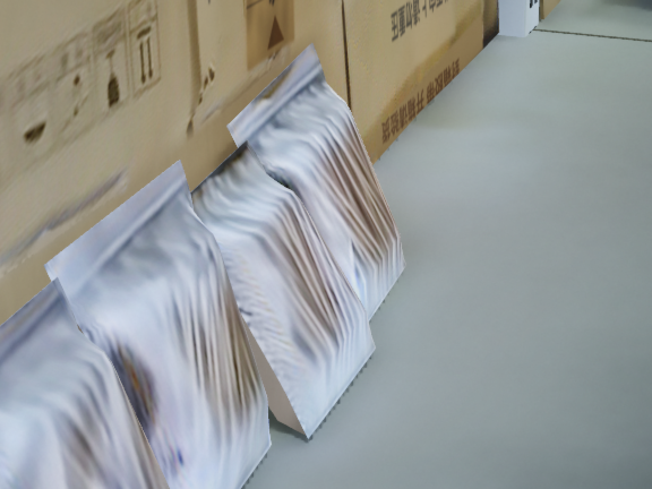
Pixel (408, 10) is how far from the camera, in inches? Answer in JSON.
=> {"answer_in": 33.9}
Please identify which of pixel (378, 189) and the white slotted shelf post at (509, 25) is nearest the camera. Answer in JSON.
=> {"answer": "pixel (378, 189)"}
Could you estimate how far pixel (5, 335) is from the camera, in inches? Answer in JSON.
=> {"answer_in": 18.9}
Pixel (62, 365): more than 8.5 inches from the lens or not? Answer in JSON.
=> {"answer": true}
What's the depth to pixel (120, 190), in inches? Answer in JSON.
=> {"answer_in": 22.9}
What's the distance between pixel (408, 10) and pixel (226, 251), in inches? Answer in JSON.
=> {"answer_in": 11.8}
Of pixel (226, 251) and pixel (17, 394), which lies nearer to the camera? Answer in JSON.
=> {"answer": "pixel (17, 394)"}
